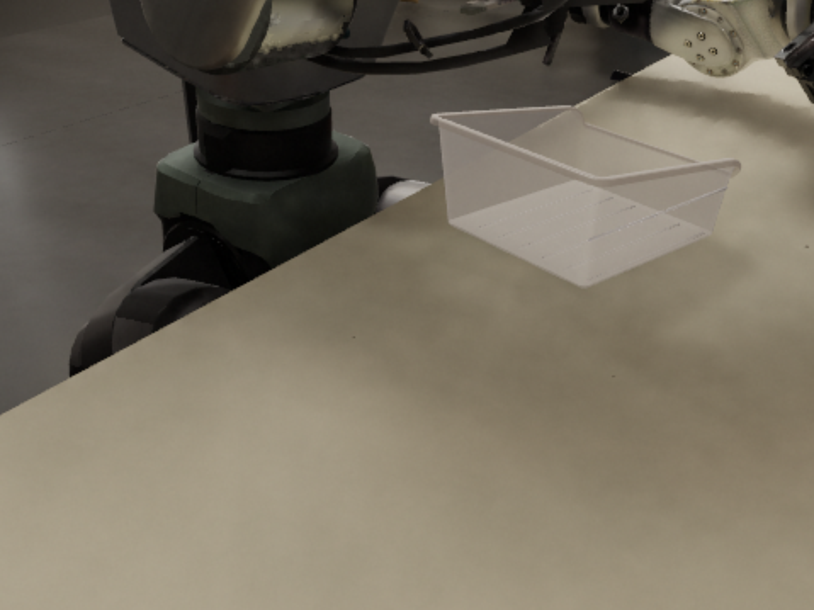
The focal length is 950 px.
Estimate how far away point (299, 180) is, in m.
0.607
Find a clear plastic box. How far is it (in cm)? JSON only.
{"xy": [558, 211], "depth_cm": 37.7}
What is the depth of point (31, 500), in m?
0.267
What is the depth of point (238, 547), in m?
0.253
